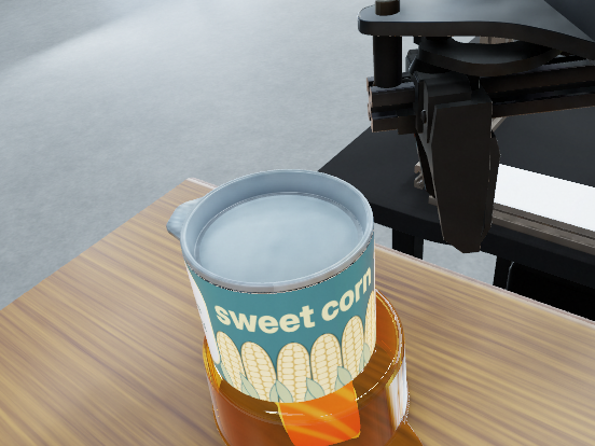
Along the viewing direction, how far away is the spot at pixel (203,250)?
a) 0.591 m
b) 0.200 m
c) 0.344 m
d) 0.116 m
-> b) 0.200 m
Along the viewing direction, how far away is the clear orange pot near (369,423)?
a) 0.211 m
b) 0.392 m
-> a) 0.211 m
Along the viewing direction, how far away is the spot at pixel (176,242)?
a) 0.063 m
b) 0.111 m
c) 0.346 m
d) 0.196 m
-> c) 0.346 m
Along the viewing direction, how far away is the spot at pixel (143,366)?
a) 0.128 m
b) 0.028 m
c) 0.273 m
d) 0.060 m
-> c) 0.273 m
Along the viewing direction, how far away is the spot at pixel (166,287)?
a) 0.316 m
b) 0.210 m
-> a) 0.316 m
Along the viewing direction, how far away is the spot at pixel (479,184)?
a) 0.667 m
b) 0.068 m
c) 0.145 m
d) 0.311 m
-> c) 0.145 m
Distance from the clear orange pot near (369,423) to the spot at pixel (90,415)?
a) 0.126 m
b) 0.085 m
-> a) 0.126 m
